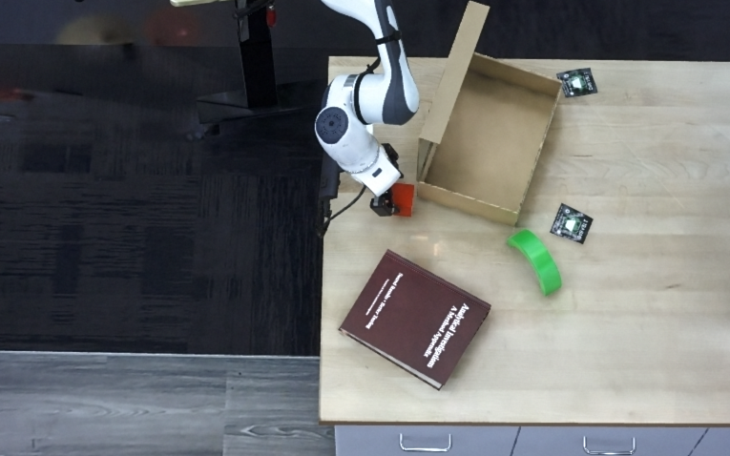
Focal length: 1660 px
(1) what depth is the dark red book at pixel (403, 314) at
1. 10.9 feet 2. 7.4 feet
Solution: 1
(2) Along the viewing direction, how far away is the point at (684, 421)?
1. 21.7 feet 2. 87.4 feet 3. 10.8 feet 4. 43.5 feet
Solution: 3
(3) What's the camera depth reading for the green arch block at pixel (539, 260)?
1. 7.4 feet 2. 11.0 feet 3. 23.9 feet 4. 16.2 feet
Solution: 2
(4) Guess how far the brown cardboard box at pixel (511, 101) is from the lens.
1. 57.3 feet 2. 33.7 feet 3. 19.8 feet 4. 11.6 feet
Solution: 4
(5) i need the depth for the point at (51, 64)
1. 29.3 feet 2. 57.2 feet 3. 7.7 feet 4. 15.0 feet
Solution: 4
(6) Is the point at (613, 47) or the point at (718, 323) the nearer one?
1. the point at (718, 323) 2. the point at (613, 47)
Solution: 1
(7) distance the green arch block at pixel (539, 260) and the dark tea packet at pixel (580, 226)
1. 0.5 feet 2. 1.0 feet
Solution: 1
